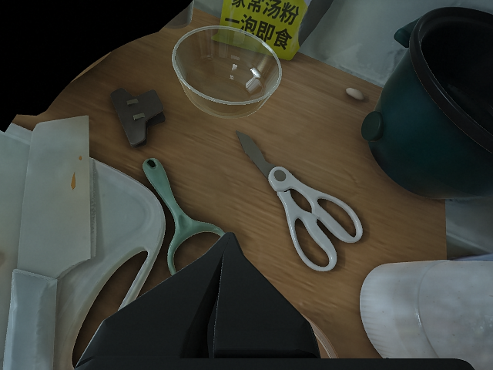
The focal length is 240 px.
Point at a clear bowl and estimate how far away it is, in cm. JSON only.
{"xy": [241, 75], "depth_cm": 32.3}
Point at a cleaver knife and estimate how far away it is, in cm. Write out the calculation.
Location: (57, 230)
Edge pixels: (19, 239), (90, 249)
Apparent span = sqrt((90 - 19)**2 + (249 - 239)**2) = 72 px
Physical span ~ 5.5 cm
Depth = focal length * physical span / apparent span = 240 * 5.5 / 72 = 18.3 cm
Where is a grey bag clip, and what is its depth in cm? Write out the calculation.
Location: (129, 111)
Edge pixels: (120, 121), (162, 104)
Apparent span = sqrt((162 - 120)**2 + (121 - 104)**2) = 45 px
Physical span ~ 5.0 cm
Depth = focal length * physical span / apparent span = 240 * 5.0 / 45 = 26.7 cm
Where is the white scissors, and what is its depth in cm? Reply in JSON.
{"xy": [273, 172], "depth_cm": 27.4}
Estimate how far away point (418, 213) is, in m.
0.296
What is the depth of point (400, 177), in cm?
28.4
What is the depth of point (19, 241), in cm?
18.8
